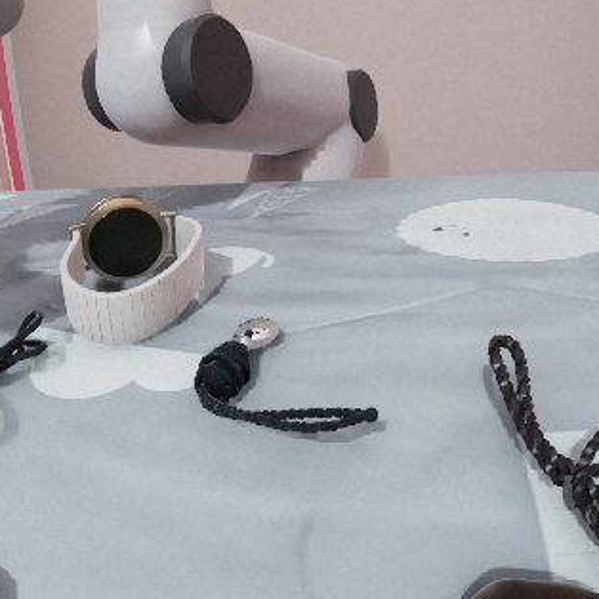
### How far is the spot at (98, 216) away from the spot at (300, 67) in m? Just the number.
0.414

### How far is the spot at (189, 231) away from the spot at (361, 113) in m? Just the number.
0.532

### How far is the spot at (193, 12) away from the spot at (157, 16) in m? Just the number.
0.035

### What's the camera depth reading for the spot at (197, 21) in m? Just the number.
0.349

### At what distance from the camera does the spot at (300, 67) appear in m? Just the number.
0.516

